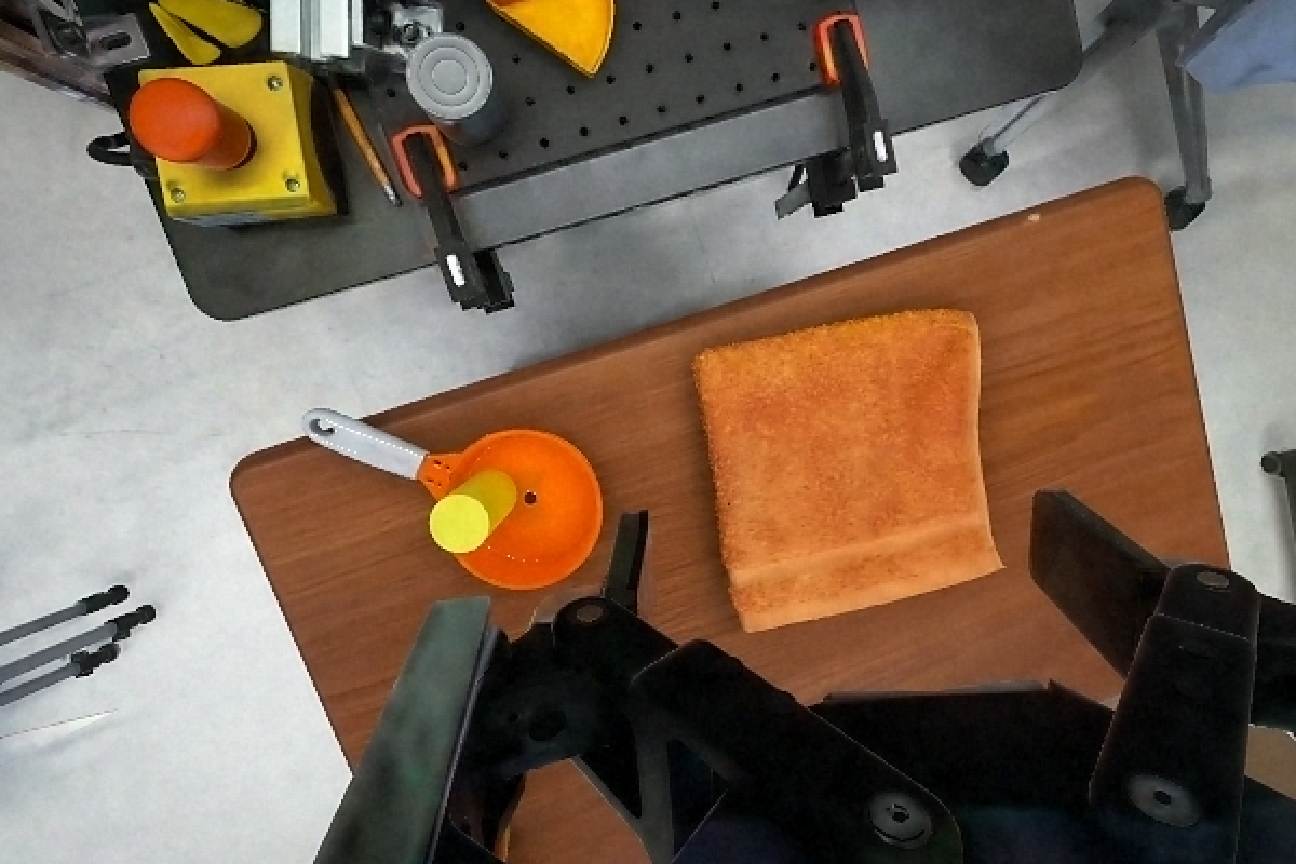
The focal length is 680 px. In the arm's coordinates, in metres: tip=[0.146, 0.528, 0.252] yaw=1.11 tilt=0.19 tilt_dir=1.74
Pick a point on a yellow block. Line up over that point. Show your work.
Yellow block: at (461, 508)
Spot straight below the gripper: (689, 381)
Error right in the image ~ -0.127 m
Error up in the image ~ -0.046 m
Image right, in the arm's axes = (cos(yaw), sin(yaw)) = (cos(1.11), sin(1.11)) = (0.445, 0.896)
Image up, in the arm's axes = (-sin(yaw), cos(yaw)) = (-0.896, 0.445)
Move = error right * image right + error up * image up = -0.127 * (0.445, 0.896) + (-0.046) * (-0.896, 0.445) = (-0.015, -0.134) m
Goal = tip + move = (0.146, 0.528) + (-0.015, -0.134) = (0.131, 0.394) m
Distance to move = sqrt((-0.015)**2 + (-0.134)**2) = 0.135 m
Lined up to begin with (within 0.02 m)? 0.135 >= 0.02, so no
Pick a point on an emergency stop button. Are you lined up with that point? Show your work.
Emergency stop button: at (184, 119)
Spot straight below the gripper: (689, 381)
Error right in the image ~ -0.229 m
Error up in the image ~ 0.145 m
Image right, in the arm's axes = (cos(yaw), sin(yaw)) = (cos(1.11), sin(1.11)) = (0.445, 0.896)
Image up, in the arm's axes = (-sin(yaw), cos(yaw)) = (-0.896, 0.445)
Move = error right * image right + error up * image up = -0.229 * (0.445, 0.896) + 0.145 * (-0.896, 0.445) = (-0.232, -0.141) m
Goal = tip + move = (0.146, 0.528) + (-0.232, -0.141) = (-0.086, 0.387) m
Distance to move = sqrt((-0.232)**2 + (-0.141)**2) = 0.271 m
Lined up (within 0.02 m)? 0.271 >= 0.02, so no
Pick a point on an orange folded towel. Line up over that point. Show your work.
Orange folded towel: at (845, 471)
Spot straight below the gripper: (689, 381)
Error right in the image ~ 0.086 m
Error up in the image ~ -0.058 m
Image right, in the arm's axes = (cos(yaw), sin(yaw)) = (cos(1.11), sin(1.11)) = (0.445, 0.896)
Image up, in the arm's axes = (-sin(yaw), cos(yaw)) = (-0.896, 0.445)
Move = error right * image right + error up * image up = 0.086 * (0.445, 0.896) + (-0.058) * (-0.896, 0.445) = (0.090, 0.051) m
Goal = tip + move = (0.146, 0.528) + (0.090, 0.051) = (0.236, 0.579) m
Distance to move = sqrt(0.090**2 + 0.051**2) = 0.103 m
Lined up to begin with (within 0.02 m)? 0.103 >= 0.02, so no
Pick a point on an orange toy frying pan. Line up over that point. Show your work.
Orange toy frying pan: at (562, 523)
Spot straight below the gripper: (689, 381)
Error right in the image ~ -0.082 m
Error up in the image ~ -0.078 m
Image right, in the arm's axes = (cos(yaw), sin(yaw)) = (cos(1.11), sin(1.11)) = (0.445, 0.896)
Image up, in the arm's axes = (-sin(yaw), cos(yaw)) = (-0.896, 0.445)
Move = error right * image right + error up * image up = -0.082 * (0.445, 0.896) + (-0.078) * (-0.896, 0.445) = (0.033, -0.108) m
Goal = tip + move = (0.146, 0.528) + (0.033, -0.108) = (0.179, 0.420) m
Distance to move = sqrt(0.033**2 + (-0.108)**2) = 0.113 m
Lined up to begin with (within 0.02 m)? 0.113 >= 0.02, so no
